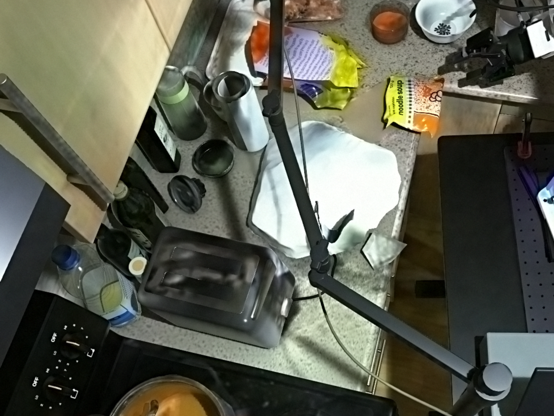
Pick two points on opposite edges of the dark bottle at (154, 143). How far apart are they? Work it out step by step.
Real size ~ 6.9 cm
Edges: (143, 150), (169, 135)
Size in the image = sqrt((169 - 143)**2 + (150 - 135)**2) = 30 px
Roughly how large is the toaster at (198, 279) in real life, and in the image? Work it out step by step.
Real size ~ 30.0 cm
Edges: (147, 267), (291, 303)
Size in the image = sqrt((291 - 147)**2 + (303 - 267)**2) = 148 px
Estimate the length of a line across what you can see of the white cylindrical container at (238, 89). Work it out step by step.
Real size ~ 8.2 cm
Edges: (225, 118), (258, 103)
Size in the image = sqrt((258 - 225)**2 + (118 - 103)**2) = 36 px
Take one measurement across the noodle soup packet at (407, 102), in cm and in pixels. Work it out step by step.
Real size ~ 13.2 cm
Edges: (385, 100), (440, 107)
Size in the image = sqrt((440 - 385)**2 + (107 - 100)**2) = 55 px
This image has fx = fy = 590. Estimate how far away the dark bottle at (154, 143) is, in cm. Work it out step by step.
Depth = focal length * real size / size in the image = 590 * 6.9 / 30 = 135.7 cm
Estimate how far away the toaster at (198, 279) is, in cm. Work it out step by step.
Depth = focal length * real size / size in the image = 590 * 30.0 / 148 = 119.6 cm
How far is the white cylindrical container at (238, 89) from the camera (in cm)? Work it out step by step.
Depth = focal length * real size / size in the image = 590 * 8.2 / 36 = 134.4 cm
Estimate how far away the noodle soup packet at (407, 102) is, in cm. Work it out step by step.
Depth = focal length * real size / size in the image = 590 * 13.2 / 55 = 141.6 cm
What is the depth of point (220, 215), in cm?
137.4
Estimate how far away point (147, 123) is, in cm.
124.6
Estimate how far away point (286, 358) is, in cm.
123.9
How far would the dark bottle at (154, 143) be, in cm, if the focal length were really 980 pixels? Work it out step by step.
Depth = focal length * real size / size in the image = 980 * 6.9 / 30 = 225.4 cm
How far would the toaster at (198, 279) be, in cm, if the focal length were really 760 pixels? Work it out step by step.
Depth = focal length * real size / size in the image = 760 * 30.0 / 148 = 154.1 cm
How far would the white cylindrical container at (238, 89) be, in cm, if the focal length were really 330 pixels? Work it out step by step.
Depth = focal length * real size / size in the image = 330 * 8.2 / 36 = 75.2 cm
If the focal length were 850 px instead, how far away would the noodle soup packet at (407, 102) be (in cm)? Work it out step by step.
Depth = focal length * real size / size in the image = 850 * 13.2 / 55 = 204.0 cm
